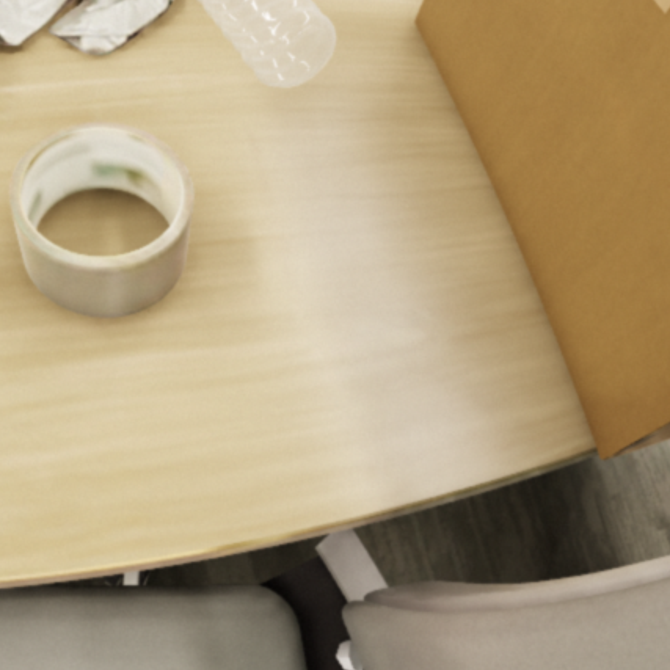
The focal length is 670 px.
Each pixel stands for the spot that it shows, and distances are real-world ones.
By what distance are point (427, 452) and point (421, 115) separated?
9.19 inches

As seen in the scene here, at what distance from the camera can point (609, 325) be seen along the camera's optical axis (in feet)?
1.076

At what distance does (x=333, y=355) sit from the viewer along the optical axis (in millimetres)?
334

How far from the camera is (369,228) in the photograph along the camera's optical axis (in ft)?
1.233

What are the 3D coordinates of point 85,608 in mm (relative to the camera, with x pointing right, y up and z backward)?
(-159, -179, -386)

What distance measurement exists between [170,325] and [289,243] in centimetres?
8.2

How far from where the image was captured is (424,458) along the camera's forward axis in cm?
32.1

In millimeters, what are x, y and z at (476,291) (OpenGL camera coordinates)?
(81, 25, -375)

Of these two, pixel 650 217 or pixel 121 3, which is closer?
pixel 650 217

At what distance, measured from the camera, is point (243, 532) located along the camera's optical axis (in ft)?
0.932

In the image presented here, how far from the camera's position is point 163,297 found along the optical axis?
12.69 inches

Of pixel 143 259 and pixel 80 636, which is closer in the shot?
pixel 143 259

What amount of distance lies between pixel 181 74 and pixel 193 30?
0.156 feet

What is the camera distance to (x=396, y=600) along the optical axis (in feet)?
1.021

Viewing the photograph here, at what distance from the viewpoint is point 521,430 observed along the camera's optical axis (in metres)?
0.342

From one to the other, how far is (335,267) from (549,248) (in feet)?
0.413

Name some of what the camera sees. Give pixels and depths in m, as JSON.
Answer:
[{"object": "brown box", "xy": [669, 36], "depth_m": 0.254}]
